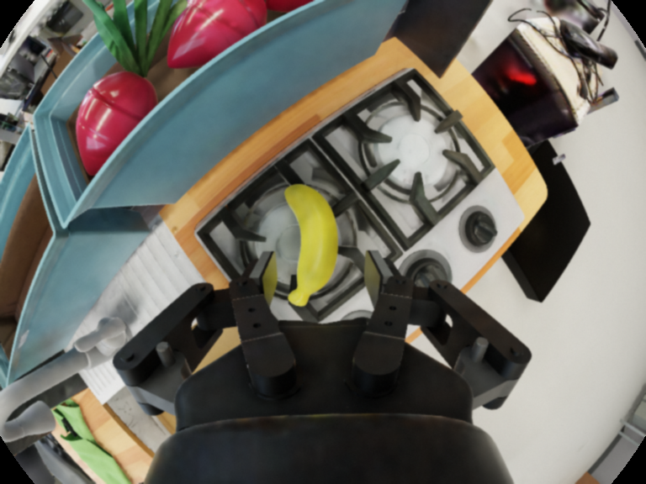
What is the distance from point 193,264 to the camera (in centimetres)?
24.5

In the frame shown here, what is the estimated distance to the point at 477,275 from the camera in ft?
0.82

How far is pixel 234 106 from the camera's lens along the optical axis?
0.14 metres

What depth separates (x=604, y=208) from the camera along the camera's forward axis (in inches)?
32.60

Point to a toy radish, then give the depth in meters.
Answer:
(118,113), 0.086 meters

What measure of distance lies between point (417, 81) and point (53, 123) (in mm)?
320

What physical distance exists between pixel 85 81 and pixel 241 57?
0.382ft

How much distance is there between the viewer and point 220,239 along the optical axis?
231 millimetres

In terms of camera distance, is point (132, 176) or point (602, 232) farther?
point (602, 232)

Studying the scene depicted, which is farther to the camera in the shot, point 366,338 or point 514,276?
point 514,276

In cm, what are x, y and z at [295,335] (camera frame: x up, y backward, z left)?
(-3.0, -8.0, 0.9)

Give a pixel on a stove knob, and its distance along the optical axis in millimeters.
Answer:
[475,227], 220 millimeters

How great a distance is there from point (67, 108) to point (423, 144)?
0.30 metres

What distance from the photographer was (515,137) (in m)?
0.25

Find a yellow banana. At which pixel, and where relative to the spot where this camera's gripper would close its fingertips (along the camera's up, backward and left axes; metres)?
[316, 271], offset (-0.006, -0.030, 0.003)

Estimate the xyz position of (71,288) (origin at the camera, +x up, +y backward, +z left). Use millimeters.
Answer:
(-37, -135, 200)

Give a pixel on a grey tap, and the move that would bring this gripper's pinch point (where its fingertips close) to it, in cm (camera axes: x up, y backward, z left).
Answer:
[65, 363], offset (-10.3, 1.2, 25.0)

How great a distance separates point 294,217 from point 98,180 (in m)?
0.16

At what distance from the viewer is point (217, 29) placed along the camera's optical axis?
0.09m

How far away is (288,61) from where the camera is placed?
129 mm

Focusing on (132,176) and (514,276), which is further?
(514,276)
